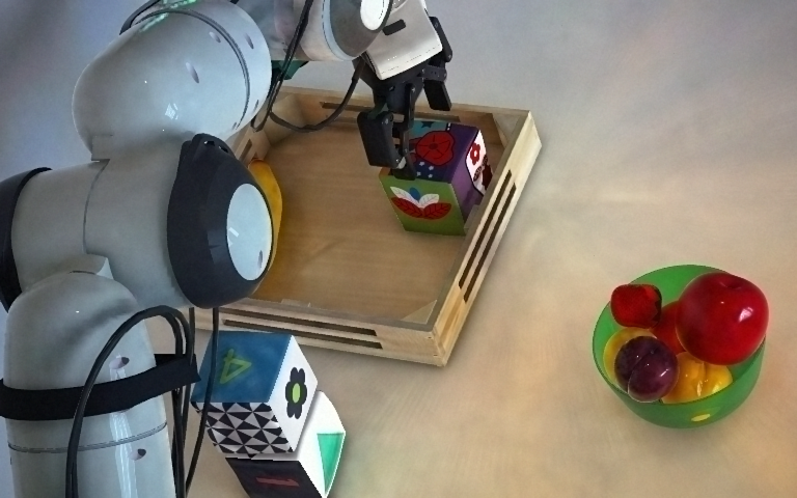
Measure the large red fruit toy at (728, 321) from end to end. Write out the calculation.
Physical span ~ 7.9 cm
Endpoints: (676, 304), (765, 334)
Span in the image = sqrt((765 - 676)**2 + (334 - 304)**2) = 94 px
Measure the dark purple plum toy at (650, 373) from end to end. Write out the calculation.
Physical span ~ 5.6 cm
Endpoints: (622, 345), (669, 392)
Span in the image = sqrt((669 - 622)**2 + (392 - 345)**2) = 66 px
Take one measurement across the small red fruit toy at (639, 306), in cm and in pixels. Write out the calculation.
Physical span ~ 4.5 cm
Endpoints: (610, 306), (661, 306)
Span in the image = 661 - 610 = 51 px
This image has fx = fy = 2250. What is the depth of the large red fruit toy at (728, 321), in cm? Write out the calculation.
Distance from the camera = focal length * physical span / span in the image = 2250 * 7.9 / 94 = 189.1 cm
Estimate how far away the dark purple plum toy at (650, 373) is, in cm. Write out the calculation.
Distance from the camera = focal length * physical span / span in the image = 2250 * 5.6 / 66 = 190.9 cm
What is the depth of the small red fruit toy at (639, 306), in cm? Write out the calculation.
Distance from the camera = focal length * physical span / span in the image = 2250 * 4.5 / 51 = 198.5 cm
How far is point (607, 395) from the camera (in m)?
2.04
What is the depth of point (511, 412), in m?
2.06
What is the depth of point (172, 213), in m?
1.54
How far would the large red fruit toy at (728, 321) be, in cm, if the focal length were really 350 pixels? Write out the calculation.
Distance from the camera = focal length * physical span / span in the image = 350 * 7.9 / 94 = 29.4 cm
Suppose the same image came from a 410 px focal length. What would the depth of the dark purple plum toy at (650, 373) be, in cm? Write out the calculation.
Distance from the camera = focal length * physical span / span in the image = 410 * 5.6 / 66 = 34.8 cm
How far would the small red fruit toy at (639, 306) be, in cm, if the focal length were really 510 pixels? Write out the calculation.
Distance from the camera = focal length * physical span / span in the image = 510 * 4.5 / 51 = 45.0 cm
